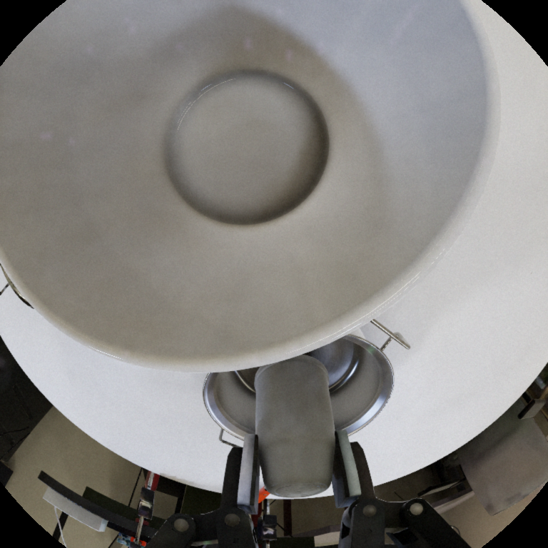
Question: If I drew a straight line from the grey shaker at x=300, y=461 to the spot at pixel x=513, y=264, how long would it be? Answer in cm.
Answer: roughly 20.6 centimeters

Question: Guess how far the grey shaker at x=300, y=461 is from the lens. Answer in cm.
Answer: roughly 7.1 centimeters

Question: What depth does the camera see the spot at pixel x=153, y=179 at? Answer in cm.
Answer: roughly 8.1 centimeters

